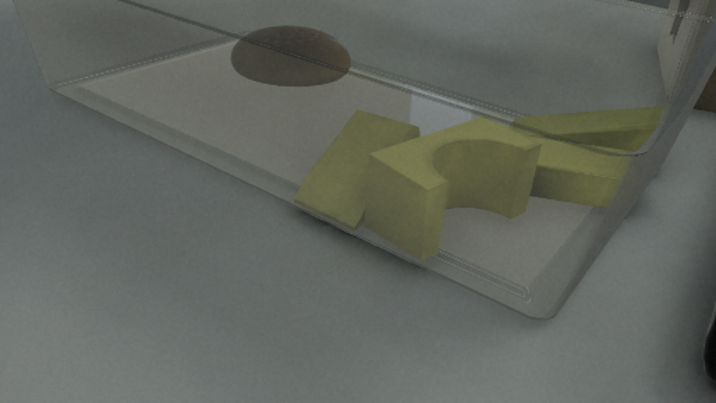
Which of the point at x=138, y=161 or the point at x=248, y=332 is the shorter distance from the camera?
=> The point at x=248, y=332.
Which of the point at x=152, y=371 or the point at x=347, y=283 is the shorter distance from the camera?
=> The point at x=152, y=371.
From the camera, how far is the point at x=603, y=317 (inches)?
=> Approx. 7.8 inches.
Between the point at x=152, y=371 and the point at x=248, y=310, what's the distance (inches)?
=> Approx. 1.4 inches.
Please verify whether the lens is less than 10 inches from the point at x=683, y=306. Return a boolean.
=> True
